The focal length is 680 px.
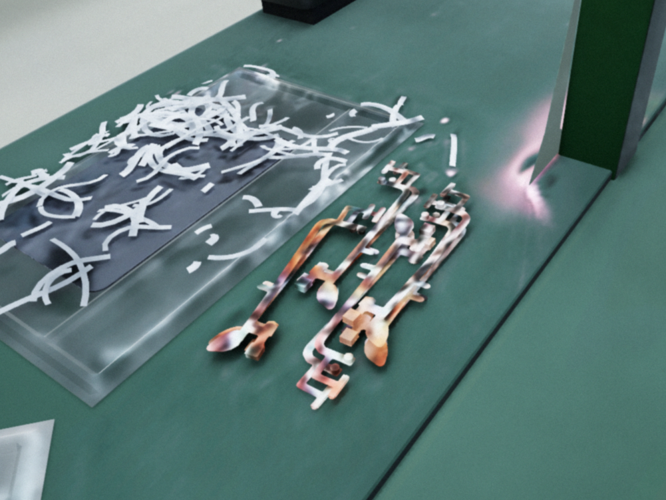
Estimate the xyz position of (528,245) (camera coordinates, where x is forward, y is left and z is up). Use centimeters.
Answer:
(38.0, -11.0, 0.3)

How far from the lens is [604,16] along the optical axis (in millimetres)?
373

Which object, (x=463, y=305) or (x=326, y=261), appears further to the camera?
(x=326, y=261)

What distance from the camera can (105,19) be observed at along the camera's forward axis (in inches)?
101.47

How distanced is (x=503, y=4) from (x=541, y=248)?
34.2 cm

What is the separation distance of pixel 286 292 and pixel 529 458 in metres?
0.151

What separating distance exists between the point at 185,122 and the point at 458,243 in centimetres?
22.7

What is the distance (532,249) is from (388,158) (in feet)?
0.409

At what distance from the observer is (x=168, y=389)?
0.327 metres

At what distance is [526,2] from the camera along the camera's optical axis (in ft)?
2.063

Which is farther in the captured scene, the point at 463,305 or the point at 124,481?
the point at 463,305

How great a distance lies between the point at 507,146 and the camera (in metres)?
0.455

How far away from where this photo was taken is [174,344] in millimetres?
348

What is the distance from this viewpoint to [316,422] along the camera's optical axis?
30.5 centimetres

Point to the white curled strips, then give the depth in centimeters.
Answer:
(150,118), 50.7 centimeters

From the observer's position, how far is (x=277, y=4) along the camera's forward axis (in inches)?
25.36

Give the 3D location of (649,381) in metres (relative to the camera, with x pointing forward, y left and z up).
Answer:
(0.313, -0.147, -0.061)

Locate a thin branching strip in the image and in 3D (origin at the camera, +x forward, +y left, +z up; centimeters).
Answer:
(401, 226), at (39.4, -4.0, 1.4)

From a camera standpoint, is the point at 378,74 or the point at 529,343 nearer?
the point at 529,343
